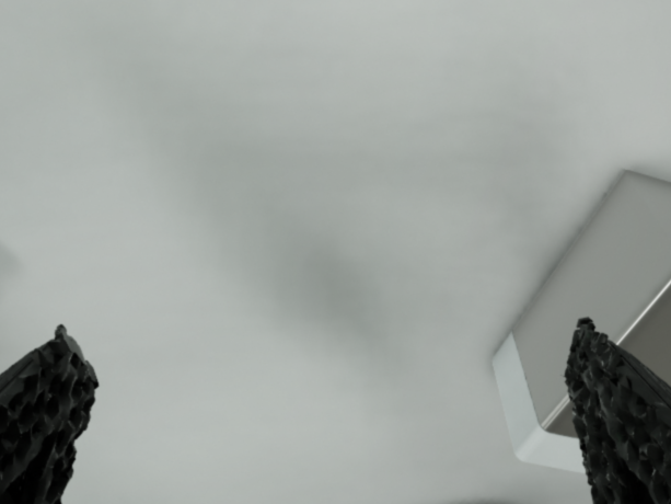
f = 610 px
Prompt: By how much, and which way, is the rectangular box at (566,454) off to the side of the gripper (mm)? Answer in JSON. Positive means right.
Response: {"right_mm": 101}

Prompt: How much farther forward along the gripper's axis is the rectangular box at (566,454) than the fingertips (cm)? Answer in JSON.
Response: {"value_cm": 7.6}

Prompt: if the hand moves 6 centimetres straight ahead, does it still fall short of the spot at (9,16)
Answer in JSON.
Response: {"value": true}

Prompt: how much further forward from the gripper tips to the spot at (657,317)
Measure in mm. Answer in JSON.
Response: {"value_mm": 77}

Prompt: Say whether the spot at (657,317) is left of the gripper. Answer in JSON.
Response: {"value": false}

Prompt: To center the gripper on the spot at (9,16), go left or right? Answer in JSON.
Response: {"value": "left"}

